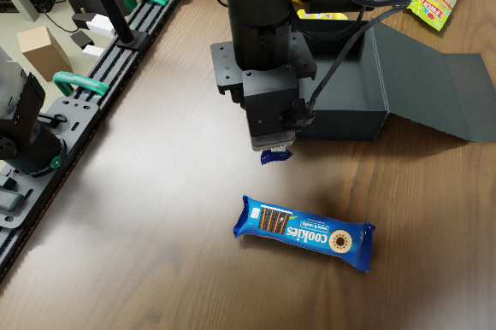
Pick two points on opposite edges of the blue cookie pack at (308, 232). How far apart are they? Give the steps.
Physical size ≈ 17.7 cm
Edges: (240, 215), (371, 248)
Size in pixels = √((371 - 240)² + (248 - 215)²) = 135 px
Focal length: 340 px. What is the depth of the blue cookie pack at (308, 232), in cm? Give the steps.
Distance = focal length × physical size / size in pixels = 340 × 17.7 / 135 = 44.6 cm
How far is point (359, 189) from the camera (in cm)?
51.3
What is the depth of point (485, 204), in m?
0.511
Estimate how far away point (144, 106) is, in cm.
57.1
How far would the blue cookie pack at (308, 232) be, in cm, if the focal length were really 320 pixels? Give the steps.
Distance = focal length × physical size / size in pixels = 320 × 17.7 / 135 = 42.0 cm
